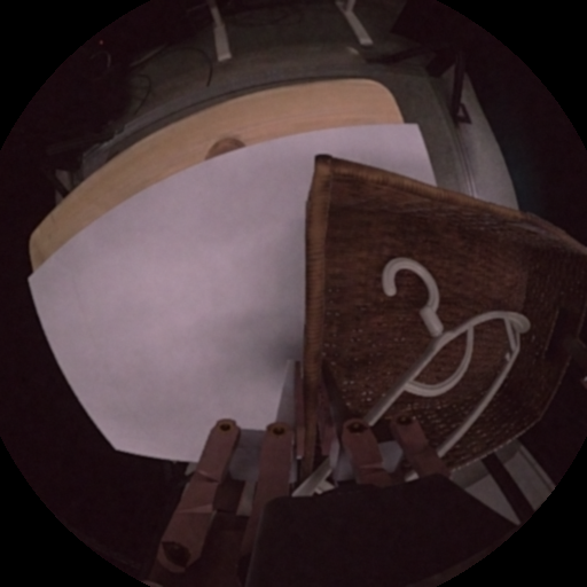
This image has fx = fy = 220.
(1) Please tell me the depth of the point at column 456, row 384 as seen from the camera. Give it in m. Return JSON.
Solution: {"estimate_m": 0.254}
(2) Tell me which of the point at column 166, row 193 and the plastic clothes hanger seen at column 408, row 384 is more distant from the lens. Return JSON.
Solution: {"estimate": "point at column 166, row 193"}
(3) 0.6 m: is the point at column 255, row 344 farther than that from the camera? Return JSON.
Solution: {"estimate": false}
